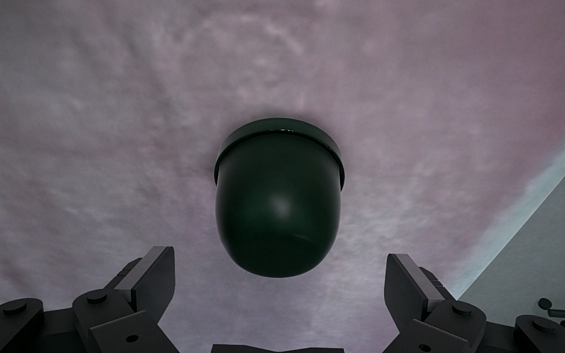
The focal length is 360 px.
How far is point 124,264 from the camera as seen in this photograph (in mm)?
329

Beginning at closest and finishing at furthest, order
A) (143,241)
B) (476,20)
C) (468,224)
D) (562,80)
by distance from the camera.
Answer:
(476,20) < (562,80) < (468,224) < (143,241)

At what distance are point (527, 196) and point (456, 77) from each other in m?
0.123

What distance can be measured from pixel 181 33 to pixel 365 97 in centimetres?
10.2

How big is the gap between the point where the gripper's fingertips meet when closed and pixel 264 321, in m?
0.291

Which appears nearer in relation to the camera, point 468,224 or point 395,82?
point 395,82

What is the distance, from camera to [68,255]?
0.320 metres

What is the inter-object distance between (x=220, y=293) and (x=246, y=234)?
0.708 ft

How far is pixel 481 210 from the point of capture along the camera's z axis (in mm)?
266

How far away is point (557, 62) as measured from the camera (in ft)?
0.599

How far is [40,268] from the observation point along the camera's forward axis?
33.7cm

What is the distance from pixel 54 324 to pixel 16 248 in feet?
0.917

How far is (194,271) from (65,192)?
13.2cm

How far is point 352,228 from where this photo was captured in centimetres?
28.4

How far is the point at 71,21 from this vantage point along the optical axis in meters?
0.173

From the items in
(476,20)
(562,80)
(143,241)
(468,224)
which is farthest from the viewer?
(143,241)

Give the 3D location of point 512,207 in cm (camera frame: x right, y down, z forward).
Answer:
(16.9, 2.3, 26.3)

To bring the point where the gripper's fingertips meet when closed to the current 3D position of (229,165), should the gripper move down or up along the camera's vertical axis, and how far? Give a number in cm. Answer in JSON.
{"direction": "up", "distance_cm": 4.4}

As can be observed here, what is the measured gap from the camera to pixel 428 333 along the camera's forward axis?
80 millimetres

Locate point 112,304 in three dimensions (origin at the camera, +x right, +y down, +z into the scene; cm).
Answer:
(-4.6, 3.4, 9.7)

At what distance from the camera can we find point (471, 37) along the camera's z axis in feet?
0.572

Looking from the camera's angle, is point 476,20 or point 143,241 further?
point 143,241

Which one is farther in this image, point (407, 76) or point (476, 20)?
point (407, 76)

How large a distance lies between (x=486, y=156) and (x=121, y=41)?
224 millimetres

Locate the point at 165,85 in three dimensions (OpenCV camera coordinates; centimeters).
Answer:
(-6.4, -5.0, 19.7)

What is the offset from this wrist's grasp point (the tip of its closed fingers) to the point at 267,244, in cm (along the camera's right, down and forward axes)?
(-0.6, -0.4, 2.8)

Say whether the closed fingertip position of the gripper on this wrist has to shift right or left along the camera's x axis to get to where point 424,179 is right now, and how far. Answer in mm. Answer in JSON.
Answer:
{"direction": "right", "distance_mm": 98}
